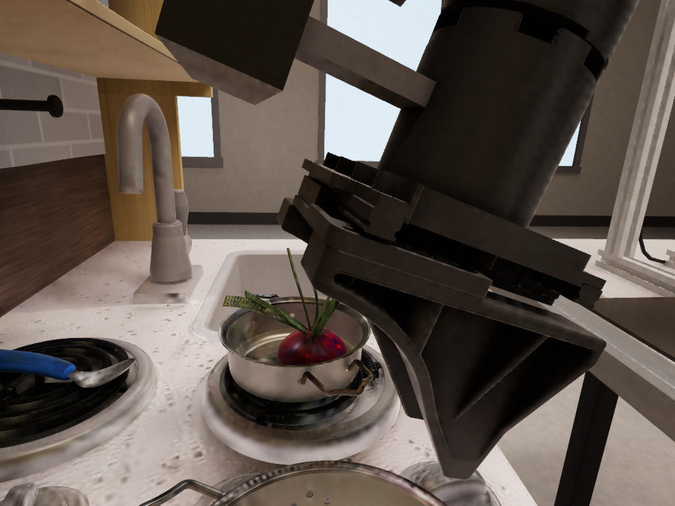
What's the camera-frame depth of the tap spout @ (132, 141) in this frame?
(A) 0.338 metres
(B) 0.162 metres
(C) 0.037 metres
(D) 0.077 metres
(A)
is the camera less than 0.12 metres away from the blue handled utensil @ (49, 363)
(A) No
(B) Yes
(A)
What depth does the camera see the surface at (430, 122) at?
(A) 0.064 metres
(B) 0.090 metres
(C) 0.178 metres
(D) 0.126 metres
(D)
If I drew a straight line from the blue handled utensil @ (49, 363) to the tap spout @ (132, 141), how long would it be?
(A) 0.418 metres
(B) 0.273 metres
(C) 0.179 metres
(C)
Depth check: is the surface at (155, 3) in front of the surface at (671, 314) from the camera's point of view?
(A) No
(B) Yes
(A)
